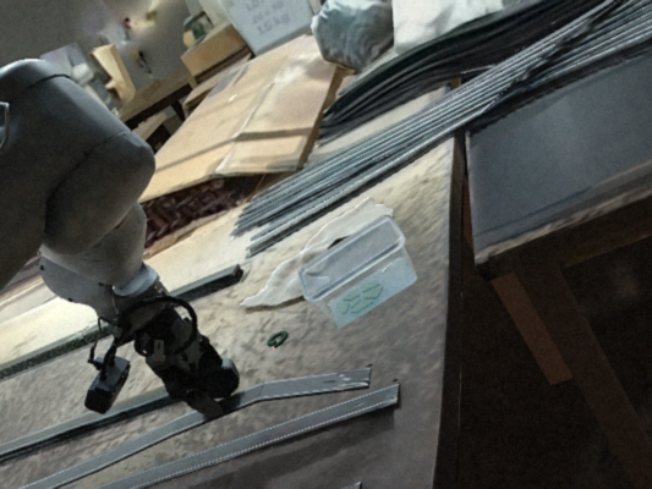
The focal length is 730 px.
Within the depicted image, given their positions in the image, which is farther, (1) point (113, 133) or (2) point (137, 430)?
(2) point (137, 430)

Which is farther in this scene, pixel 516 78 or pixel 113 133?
pixel 516 78

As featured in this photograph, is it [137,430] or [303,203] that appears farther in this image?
[303,203]

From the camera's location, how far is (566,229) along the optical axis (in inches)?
39.96

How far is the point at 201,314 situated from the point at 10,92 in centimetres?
99.2

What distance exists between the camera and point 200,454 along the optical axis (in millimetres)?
1001

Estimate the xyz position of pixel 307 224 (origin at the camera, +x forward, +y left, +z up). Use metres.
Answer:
(1.510, 0.038, 0.042)

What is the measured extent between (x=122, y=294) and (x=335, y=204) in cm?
74.3

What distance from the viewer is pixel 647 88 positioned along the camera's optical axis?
1.204m

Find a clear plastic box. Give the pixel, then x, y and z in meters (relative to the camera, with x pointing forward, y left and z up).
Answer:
(383, 276), at (1.050, -0.083, -0.047)

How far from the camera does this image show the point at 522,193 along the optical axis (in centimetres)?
115.8

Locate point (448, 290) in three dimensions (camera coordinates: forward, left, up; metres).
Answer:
(1.004, -0.169, -0.063)

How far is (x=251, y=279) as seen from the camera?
1.434 m

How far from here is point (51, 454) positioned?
4.186ft

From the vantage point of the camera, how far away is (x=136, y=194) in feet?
1.712

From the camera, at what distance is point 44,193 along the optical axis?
451mm

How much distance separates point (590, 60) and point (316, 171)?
25.12 inches

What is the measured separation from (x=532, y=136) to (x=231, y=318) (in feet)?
2.083
